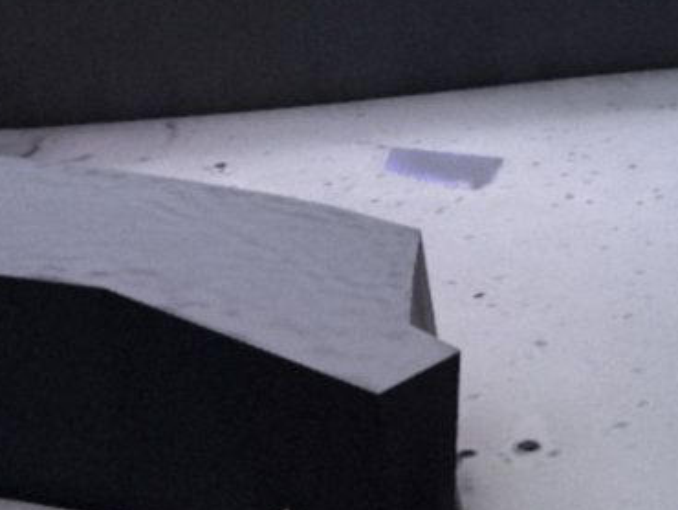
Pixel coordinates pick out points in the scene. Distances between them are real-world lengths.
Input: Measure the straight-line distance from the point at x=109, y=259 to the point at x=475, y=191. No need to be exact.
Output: 0.5 metres
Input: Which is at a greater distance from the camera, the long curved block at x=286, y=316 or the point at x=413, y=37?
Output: the point at x=413, y=37
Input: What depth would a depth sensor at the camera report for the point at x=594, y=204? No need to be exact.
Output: 1.5 metres
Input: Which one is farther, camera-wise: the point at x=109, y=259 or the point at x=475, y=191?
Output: the point at x=475, y=191
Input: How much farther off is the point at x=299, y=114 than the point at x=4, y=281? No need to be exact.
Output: 0.5 metres
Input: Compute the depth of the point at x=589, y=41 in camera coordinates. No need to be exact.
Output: 1.7 metres
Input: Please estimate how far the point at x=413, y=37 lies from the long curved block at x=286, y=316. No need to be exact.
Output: 0.6 metres
